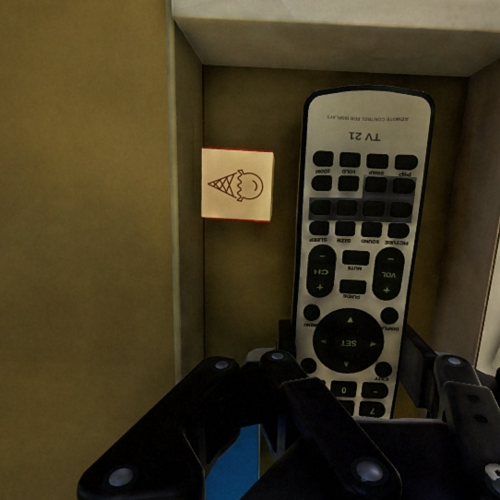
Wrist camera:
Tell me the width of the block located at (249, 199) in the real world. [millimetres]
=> 28
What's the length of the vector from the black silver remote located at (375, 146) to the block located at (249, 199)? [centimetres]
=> 5.2
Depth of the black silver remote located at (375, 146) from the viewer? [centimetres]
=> 13.1
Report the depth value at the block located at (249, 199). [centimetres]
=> 13.7
